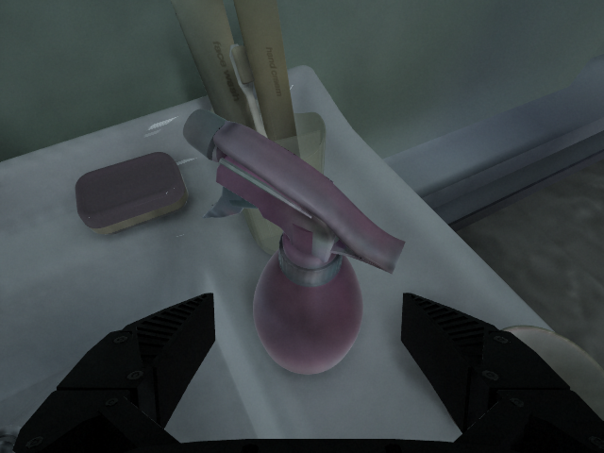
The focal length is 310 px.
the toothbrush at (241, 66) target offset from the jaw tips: left 49 mm; up 157 mm; forward 62 mm
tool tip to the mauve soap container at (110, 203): 230 mm
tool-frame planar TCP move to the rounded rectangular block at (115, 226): left 189 mm; up 28 mm
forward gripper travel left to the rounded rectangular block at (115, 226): 122 mm
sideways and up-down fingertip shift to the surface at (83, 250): left 227 mm; up 3 mm
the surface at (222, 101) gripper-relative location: left 74 mm; up 143 mm; forward 105 mm
